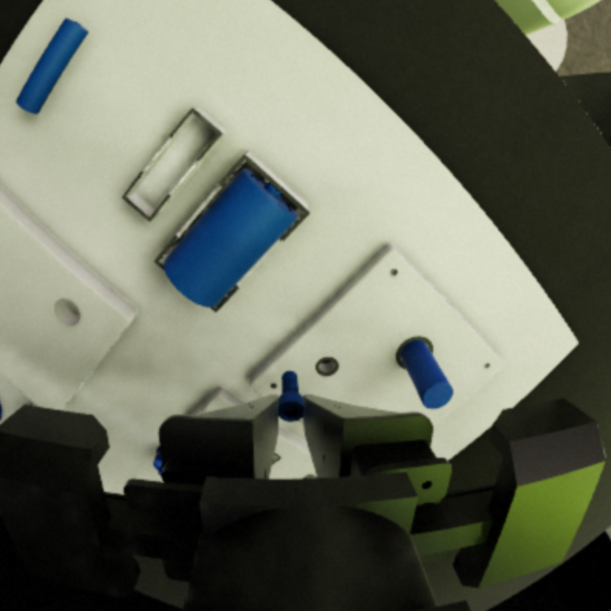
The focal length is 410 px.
Q: How much distance separates the camera from pixel (580, 545)? Round it.
A: ~40 centimetres
Q: What depth would a depth sensor at the camera report for the small blue bolt near (291, 401)? Round it.
A: ~18 centimetres
Q: Check which of pixel (594, 378) and the large blue cylinder near (256, 212) is farther from the camera.
A: pixel (594, 378)
Q: Guess how far the blue rod near (64, 37) is from the lens. Round it.
A: ~14 centimetres
Q: What's the range from the camera to pixel (212, 300)? Round it.
A: ~18 centimetres
Q: How far is pixel (406, 505) from me, looking through this camera? Round it.
A: ~8 centimetres
Q: Less than 8 centimetres from the camera: is that where pixel (435, 161) is?
A: no
